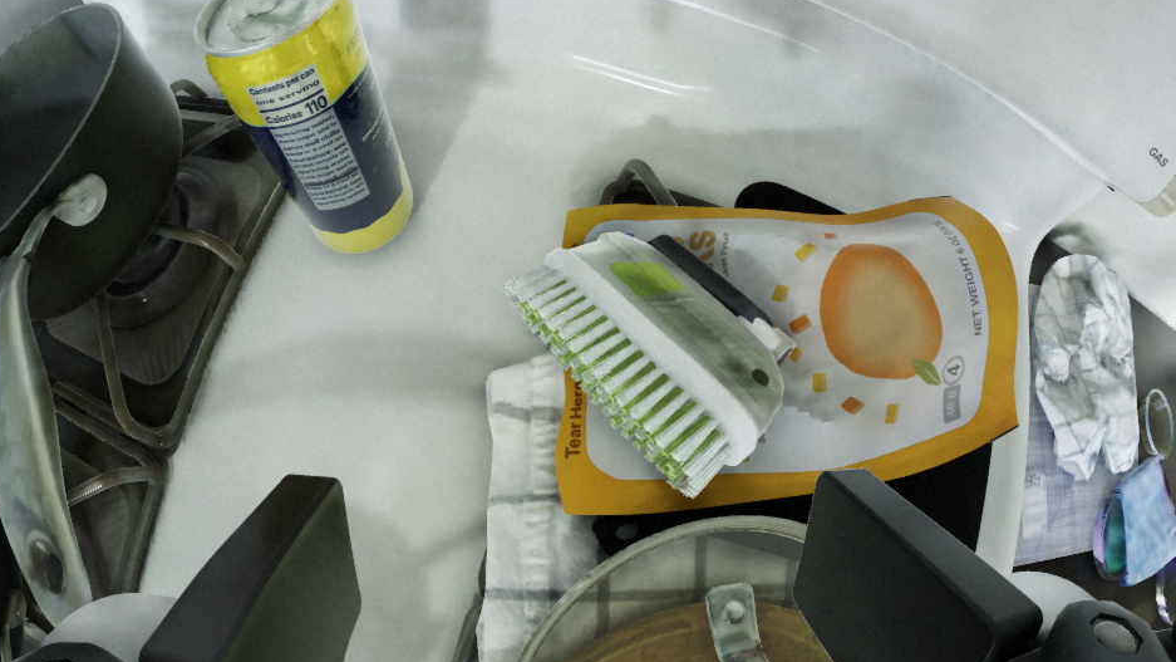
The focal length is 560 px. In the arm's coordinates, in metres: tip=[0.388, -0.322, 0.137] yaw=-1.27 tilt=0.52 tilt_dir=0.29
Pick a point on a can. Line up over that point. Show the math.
Can: at (285, 21)
Where the gripper would land: (549, 516)
Offset right in the picture ~ -0.085 m
Offset up in the picture ~ 0.144 m
Picture right, in the arm's axes = (cos(yaw), sin(yaw)) = (cos(-1.27), sin(-1.27)) = (0.296, -0.955)
Picture up, in the arm's axes = (-sin(yaw), cos(yaw)) = (0.955, 0.296)
Move = offset right * picture right + offset up * picture up = -0.085 * (0.296, -0.955) + 0.144 * (0.955, 0.296) = (0.112, 0.124) m
Goal = tip + move = (0.388, -0.322) + (0.112, 0.124) = (0.500, -0.198) m
Length of the move = sqrt(0.112**2 + 0.124**2) = 0.167 m
Lined up already (within 0.02 m)? 0.167 >= 0.02, so no
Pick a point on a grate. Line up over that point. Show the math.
Grate: at (148, 436)
Where the gripper would land: (549, 516)
Offset right in the picture ~ -0.198 m
Offset up in the picture ~ 0.028 m
Picture right, in the arm's axes = (cos(yaw), sin(yaw)) = (cos(-1.27), sin(-1.27)) = (0.296, -0.955)
Picture up, in the arm's axes = (-sin(yaw), cos(yaw)) = (0.955, 0.296)
Move = offset right * picture right + offset up * picture up = -0.198 * (0.296, -0.955) + 0.028 * (0.955, 0.296) = (-0.032, 0.197) m
Goal = tip + move = (0.388, -0.322) + (-0.032, 0.197) = (0.356, -0.125) m
Length of the move = sqrt((-0.032)**2 + 0.197**2) = 0.200 m
Lined up already (within 0.02 m)? 0.200 >= 0.02, so no
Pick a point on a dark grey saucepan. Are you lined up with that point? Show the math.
Dark grey saucepan: at (68, 176)
Where the gripper would land: (549, 516)
Offset right in the picture ~ -0.199 m
Offset up in the picture ~ 0.120 m
Picture right, in the arm's axes = (cos(yaw), sin(yaw)) = (cos(-1.27), sin(-1.27)) = (0.296, -0.955)
Picture up, in the arm's axes = (-sin(yaw), cos(yaw)) = (0.955, 0.296)
Move = offset right * picture right + offset up * picture up = -0.199 * (0.296, -0.955) + 0.120 * (0.955, 0.296) = (0.056, 0.226) m
Goal = tip + move = (0.388, -0.322) + (0.056, 0.226) = (0.444, -0.096) m
Length of the move = sqrt(0.056**2 + 0.226**2) = 0.233 m
Lined up (within 0.02 m)? 0.233 >= 0.02, so no
